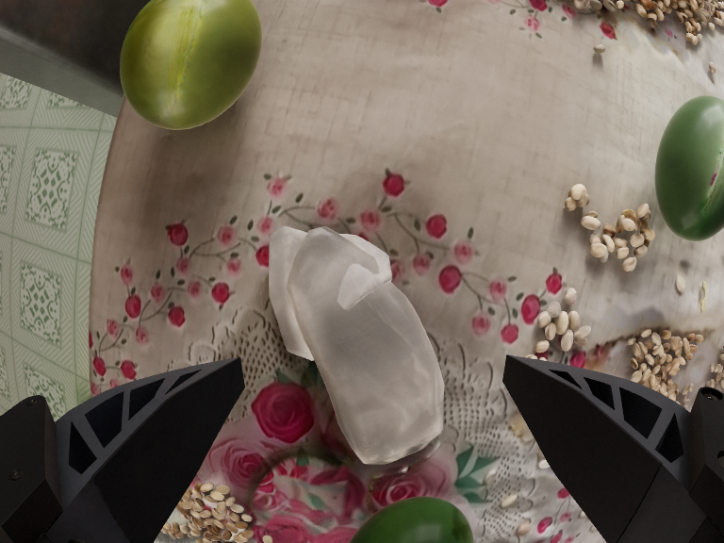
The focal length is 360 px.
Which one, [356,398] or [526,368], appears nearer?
[526,368]

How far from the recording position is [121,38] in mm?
175

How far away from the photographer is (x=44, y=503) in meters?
0.031

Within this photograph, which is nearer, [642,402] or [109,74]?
[642,402]

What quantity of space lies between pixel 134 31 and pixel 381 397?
0.596 feet

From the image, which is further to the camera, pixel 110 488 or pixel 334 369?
pixel 334 369

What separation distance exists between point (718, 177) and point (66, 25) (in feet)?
1.143

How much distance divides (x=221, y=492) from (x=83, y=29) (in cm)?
29.3

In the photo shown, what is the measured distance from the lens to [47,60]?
131mm

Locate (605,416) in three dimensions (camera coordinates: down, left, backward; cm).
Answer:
(3.1, -5.2, -6.1)

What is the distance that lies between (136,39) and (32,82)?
0.188 meters

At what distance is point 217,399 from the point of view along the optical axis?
0.311ft

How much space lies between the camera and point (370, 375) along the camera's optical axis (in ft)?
0.477

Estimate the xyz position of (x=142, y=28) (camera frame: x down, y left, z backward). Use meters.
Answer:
(-0.092, 0.083, -0.099)

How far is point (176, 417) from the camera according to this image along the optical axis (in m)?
0.074

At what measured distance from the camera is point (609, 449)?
0.058 meters

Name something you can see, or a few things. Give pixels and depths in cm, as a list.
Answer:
- white wrapped packet (397,403): 14.9 cm

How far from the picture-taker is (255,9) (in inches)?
4.77
